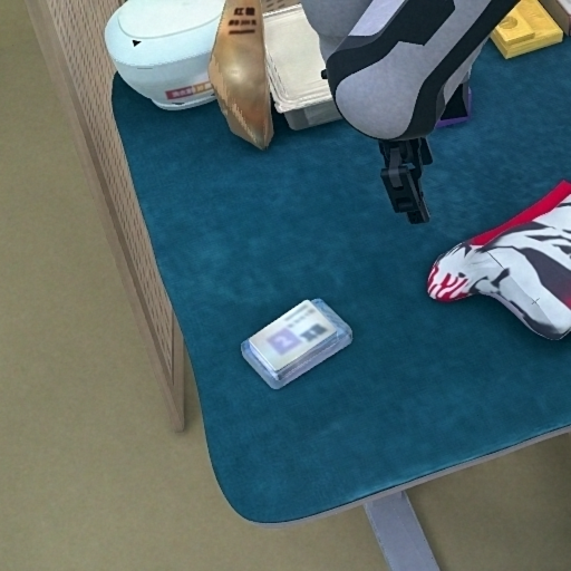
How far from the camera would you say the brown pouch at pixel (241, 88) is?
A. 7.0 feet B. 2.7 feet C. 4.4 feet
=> C
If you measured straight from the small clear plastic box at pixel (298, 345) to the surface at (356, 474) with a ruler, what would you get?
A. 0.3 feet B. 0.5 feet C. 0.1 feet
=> B
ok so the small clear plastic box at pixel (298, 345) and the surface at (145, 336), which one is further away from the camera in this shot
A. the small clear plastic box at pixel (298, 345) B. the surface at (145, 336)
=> B
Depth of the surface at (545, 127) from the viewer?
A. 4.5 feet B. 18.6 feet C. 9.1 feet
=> A
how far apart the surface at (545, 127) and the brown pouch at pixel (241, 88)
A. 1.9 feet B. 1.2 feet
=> B
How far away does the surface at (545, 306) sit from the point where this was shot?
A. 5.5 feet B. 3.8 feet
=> B
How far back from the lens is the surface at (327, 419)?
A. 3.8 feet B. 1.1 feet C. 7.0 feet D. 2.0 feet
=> A
